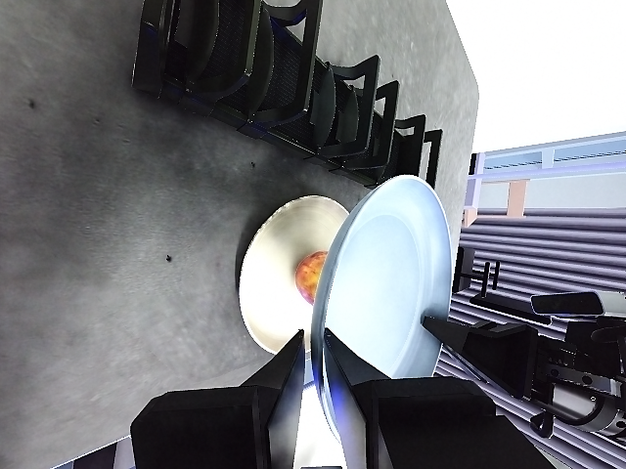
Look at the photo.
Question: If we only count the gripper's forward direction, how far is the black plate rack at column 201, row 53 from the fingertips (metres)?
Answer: 0.056 metres

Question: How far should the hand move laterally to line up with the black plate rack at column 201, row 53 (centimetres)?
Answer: 8.3 centimetres to the left

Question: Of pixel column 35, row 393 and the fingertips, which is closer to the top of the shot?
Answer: The fingertips

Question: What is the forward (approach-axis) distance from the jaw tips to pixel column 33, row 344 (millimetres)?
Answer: 17 millimetres

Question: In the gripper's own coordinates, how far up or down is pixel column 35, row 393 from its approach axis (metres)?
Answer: 0.046 metres down

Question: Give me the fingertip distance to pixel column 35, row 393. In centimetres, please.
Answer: 19.2 centimetres

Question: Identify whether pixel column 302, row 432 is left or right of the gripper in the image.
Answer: Left

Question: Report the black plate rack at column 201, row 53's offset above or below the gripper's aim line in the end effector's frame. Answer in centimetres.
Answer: 19.4 centimetres up

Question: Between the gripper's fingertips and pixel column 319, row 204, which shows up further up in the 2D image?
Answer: Pixel column 319, row 204

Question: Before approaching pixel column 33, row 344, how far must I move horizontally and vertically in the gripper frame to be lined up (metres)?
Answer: 0.183 metres to the left and 0.012 metres down

